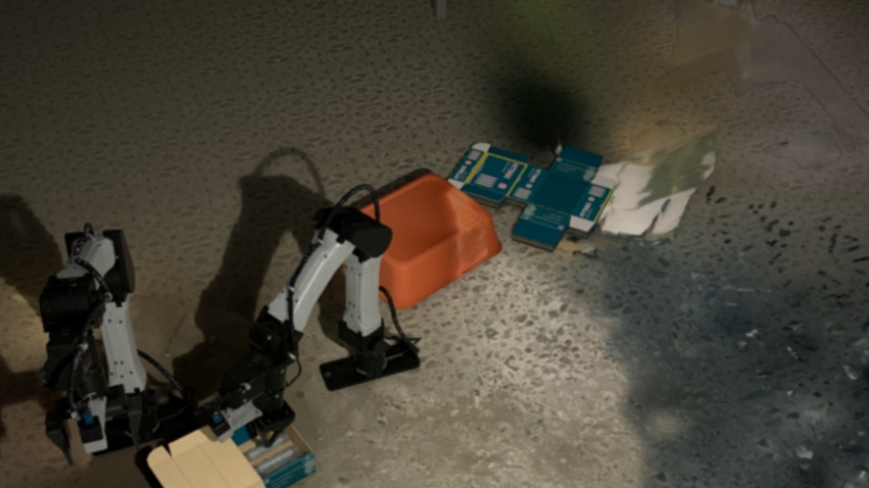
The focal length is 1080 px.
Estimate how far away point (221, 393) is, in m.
1.884
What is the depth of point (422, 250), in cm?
234.8
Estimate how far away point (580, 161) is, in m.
2.706
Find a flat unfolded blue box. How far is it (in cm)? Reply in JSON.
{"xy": [552, 193], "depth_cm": 261.4}
